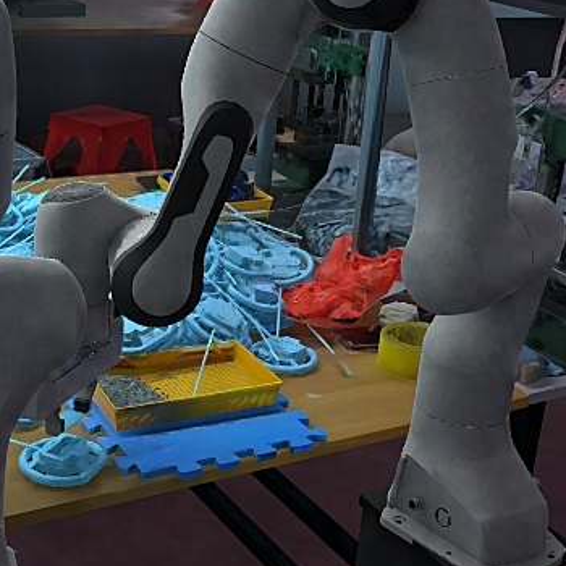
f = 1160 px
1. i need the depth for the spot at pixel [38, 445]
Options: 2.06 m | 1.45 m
1.45 m
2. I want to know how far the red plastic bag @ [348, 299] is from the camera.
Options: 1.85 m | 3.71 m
1.85 m
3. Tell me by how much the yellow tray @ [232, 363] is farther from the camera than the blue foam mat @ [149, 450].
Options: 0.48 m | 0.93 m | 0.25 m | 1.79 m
0.25 m
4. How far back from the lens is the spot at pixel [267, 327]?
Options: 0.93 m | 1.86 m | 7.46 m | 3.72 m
1.86 m
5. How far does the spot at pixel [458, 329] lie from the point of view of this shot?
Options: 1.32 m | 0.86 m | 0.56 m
1.32 m
